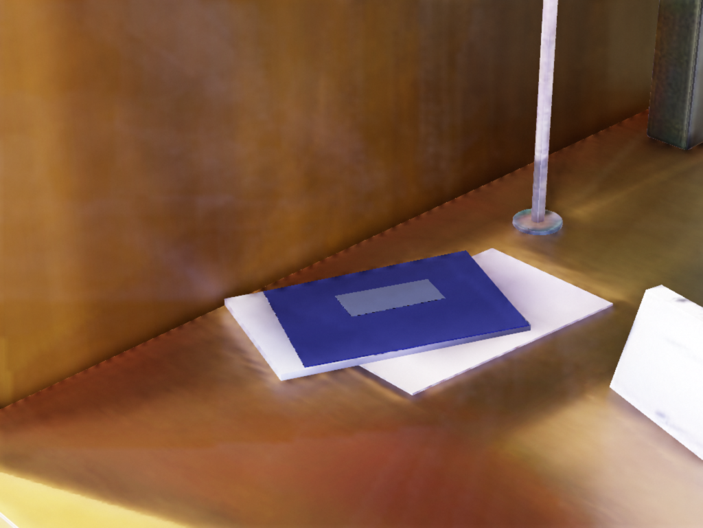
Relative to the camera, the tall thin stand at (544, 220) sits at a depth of five hundred sixty-seven millimetres.
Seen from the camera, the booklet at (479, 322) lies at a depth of four hundred ninety-nine millimetres.
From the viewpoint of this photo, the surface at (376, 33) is five hundred twenty-five millimetres away.
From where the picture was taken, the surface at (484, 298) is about five hundred thirteen millimetres away.
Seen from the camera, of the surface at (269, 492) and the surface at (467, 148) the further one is the surface at (467, 148).
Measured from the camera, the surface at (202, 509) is four hundred twenty-one millimetres away.
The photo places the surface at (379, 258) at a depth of five hundred forty-seven millimetres.
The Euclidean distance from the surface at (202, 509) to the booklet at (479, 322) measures one hundred twenty-five millimetres.
